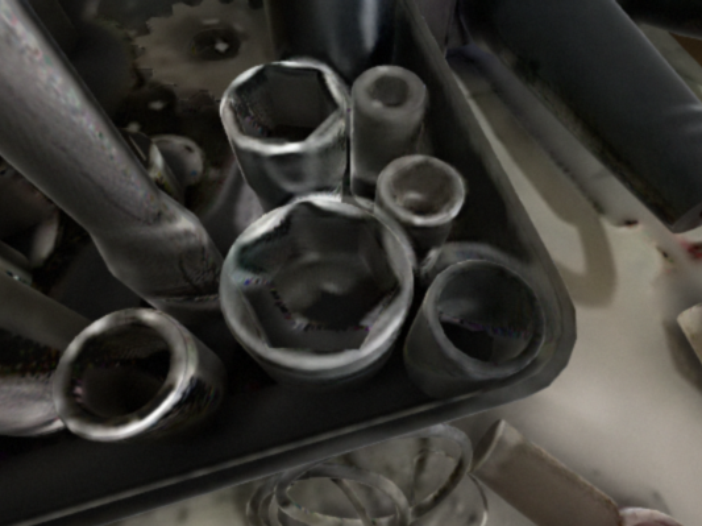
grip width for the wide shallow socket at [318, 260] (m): 0.04
